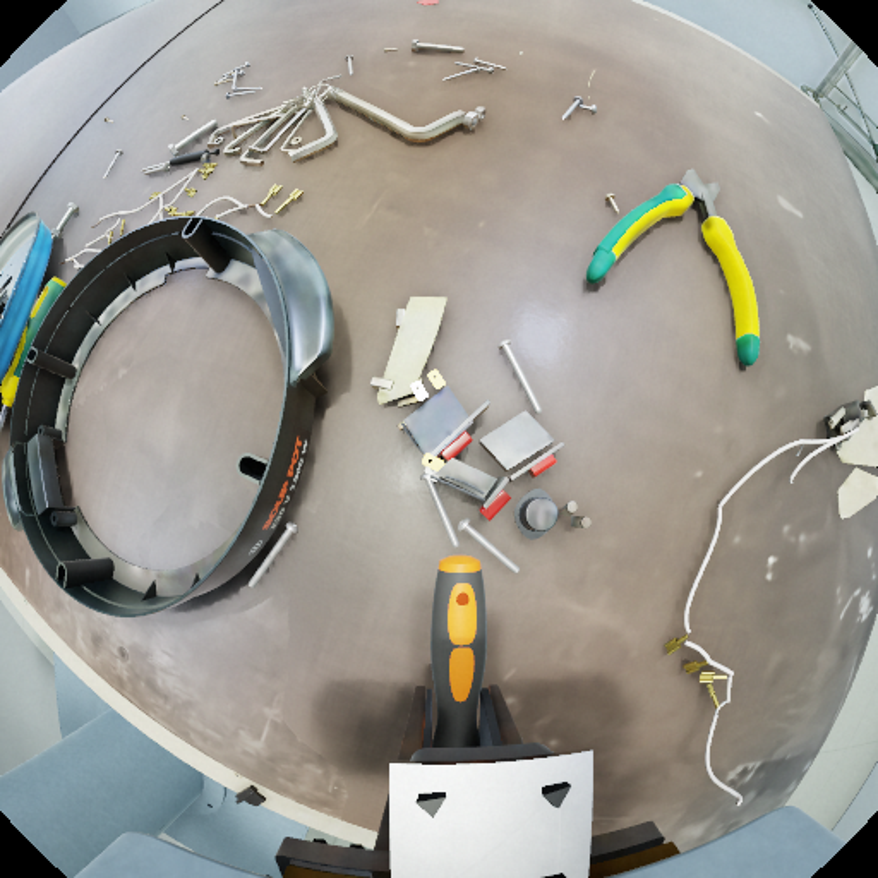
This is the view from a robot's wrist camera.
Input: nearest to the jaws — the white wire at (x=837, y=420) or the grey switch block at (x=450, y=420)?
Output: The grey switch block.
Input: Identify whether the grey flanged cylinder at (x=537, y=520) is left or right of the gripper in the image.
Output: Right.
Input: Figure out whether the pale yellow strip lies left or right of the hand.
Output: Left.
Input: Straight-line distance, gripper fingertips to the black plastic ring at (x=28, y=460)?
Output: 296 mm.
